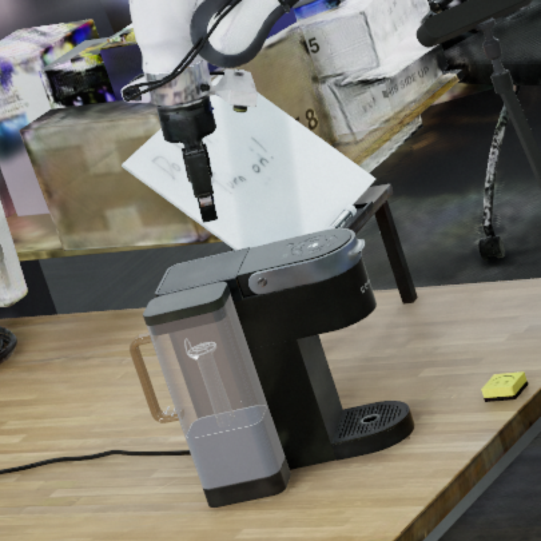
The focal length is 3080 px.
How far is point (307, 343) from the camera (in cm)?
443.3
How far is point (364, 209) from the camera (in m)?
4.791
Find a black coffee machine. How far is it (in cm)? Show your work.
Location: (321, 287)
Opposite edges: (255, 247), (306, 465)
Size in the image = sqrt((306 - 255)^2 + (465 - 247)^2) = 224 px
Real size: about 32.5 cm
Depth = focal length * real size / size in the image = 3080 * 32.5 / 224 = 446.9 cm
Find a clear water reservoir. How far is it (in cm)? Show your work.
Location: (201, 354)
Opposite edges: (153, 418), (260, 382)
Size in the image = sqrt((260 - 153)^2 + (418 - 382)^2) = 113 px
Real size: about 16.3 cm
Depth = focal length * real size / size in the image = 3080 * 16.3 / 113 = 444.3 cm
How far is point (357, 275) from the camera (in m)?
4.358
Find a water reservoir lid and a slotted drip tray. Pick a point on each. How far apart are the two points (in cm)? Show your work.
Water reservoir lid: pixel (219, 297), depth: about 430.6 cm
Slotted drip tray: pixel (397, 406), depth: about 448.2 cm
Gap in the image plane: about 30.8 cm
Depth gap = 448.2 - 430.6 = 17.6 cm
Distance = sqrt(gap in the image plane^2 + depth gap^2) = sqrt(30.8^2 + 17.6^2) = 35.5 cm
